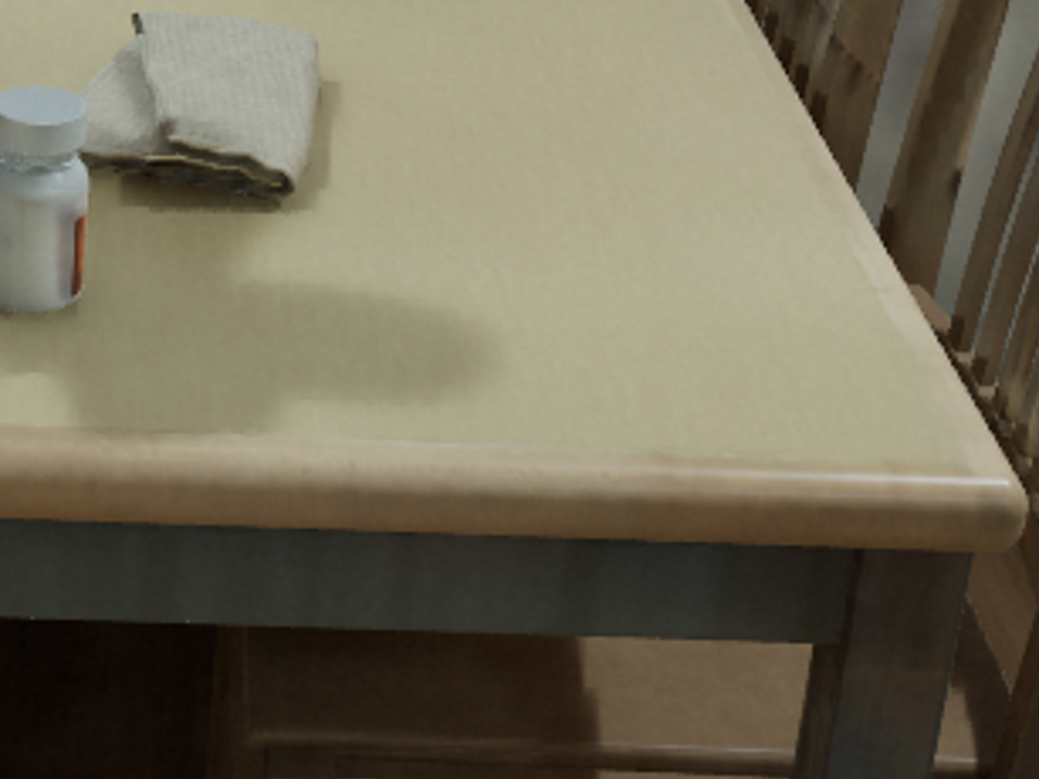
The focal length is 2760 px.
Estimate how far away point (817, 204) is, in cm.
149.1
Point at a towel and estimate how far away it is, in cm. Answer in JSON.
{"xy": [177, 110], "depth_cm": 147.6}
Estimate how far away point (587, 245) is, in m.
1.420
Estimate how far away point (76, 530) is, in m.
1.236
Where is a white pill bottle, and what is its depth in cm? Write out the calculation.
Position in the image: (32, 238)
Edges: (30, 311), (35, 156)
Size in the image = √((35 − 30)² + (311 − 156)²) = 155 px
Physical size ≈ 7.6 cm
Depth = focal length × physical size / size in the image = 2760 × 7.6 / 155 = 135.3 cm
